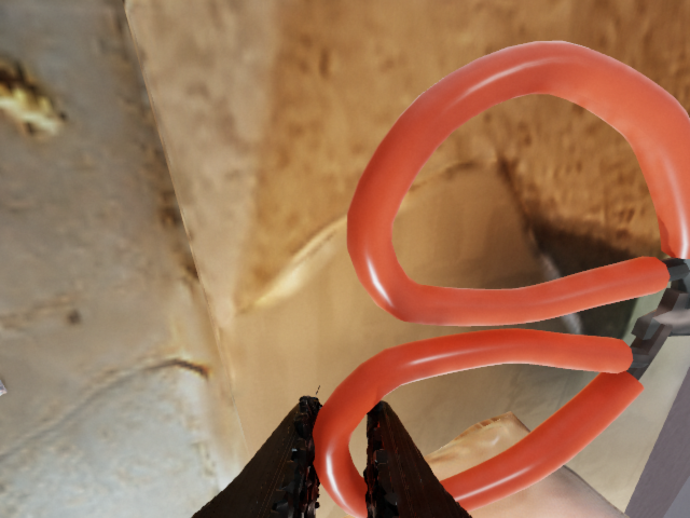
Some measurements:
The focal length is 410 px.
* **the point at (662, 132)/the point at (597, 396) farther from lens:** the point at (597, 396)
* **the point at (523, 291) vs the point at (445, 135) nearer camera:** the point at (445, 135)
* **range to the red handled shears seen at (632, 108):** 75 mm
* **line length the point at (445, 135) to the red handled shears seen at (632, 108):** 40 mm
* **depth of the point at (386, 216):** 64 mm
